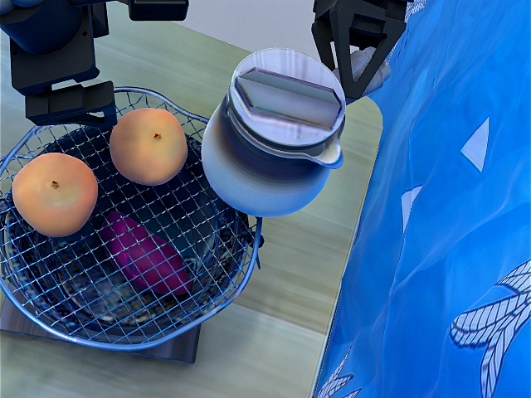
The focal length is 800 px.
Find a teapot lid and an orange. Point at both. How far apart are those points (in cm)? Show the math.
Teapot lid: at (269, 87), depth ≈ 65.7 cm
Orange: at (45, 183), depth ≈ 70.1 cm
Offset in the image plane ≈ 21.1 cm
Depth offset = 70.1 - 65.7 = 4.4 cm
Straight-line distance = √(offset in the image plane² + depth offset²) = √(21.1² + 4.4²) = 21.6 cm
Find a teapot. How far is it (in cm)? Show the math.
Position in the image: (243, 181)
Edges: (201, 142), (330, 172)
Span in pixels = √((330 - 201)² + (172 - 142)²) = 132 px
True span ≈ 11.6 cm
Depth = focal length · true span / span in pixels = 800 · 11.6 / 132 = 70.3 cm
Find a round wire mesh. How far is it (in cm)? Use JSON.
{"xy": [251, 267], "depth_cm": 76.7}
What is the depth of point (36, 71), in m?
0.589
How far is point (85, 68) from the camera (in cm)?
57.9
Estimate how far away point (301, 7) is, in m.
2.022
